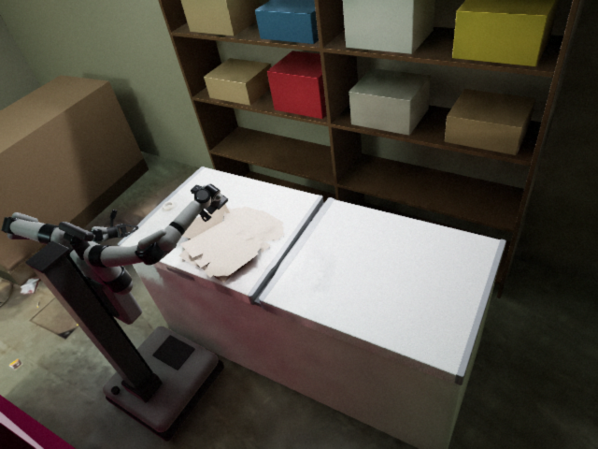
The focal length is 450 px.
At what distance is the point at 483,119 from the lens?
6.899 ft

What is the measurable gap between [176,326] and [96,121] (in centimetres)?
197.3

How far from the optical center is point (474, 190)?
2.62 metres

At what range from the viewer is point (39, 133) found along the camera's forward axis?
129.26 inches

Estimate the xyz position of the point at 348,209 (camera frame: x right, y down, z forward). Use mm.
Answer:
(248, -76, 2242)

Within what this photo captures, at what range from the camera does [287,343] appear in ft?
6.84

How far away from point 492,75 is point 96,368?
2.80 m

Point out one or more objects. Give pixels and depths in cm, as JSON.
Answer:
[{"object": "white rectangular slab", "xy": [417, 266], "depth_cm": 192.1}, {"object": "cardboard blank", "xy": [254, 224], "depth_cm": 225.6}]

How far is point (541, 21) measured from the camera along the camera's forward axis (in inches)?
67.27

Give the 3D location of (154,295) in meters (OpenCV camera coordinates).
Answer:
(-0.807, 0.394, 2.528)

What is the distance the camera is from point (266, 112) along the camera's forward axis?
2.75m

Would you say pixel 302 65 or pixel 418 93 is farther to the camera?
pixel 302 65

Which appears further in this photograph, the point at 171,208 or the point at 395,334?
the point at 171,208

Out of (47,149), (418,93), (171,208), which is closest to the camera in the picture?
(418,93)

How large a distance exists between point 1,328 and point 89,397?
39.29 inches

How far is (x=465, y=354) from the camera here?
1.60 meters

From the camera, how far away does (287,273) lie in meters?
1.99

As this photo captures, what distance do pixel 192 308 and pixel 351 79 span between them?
1562mm
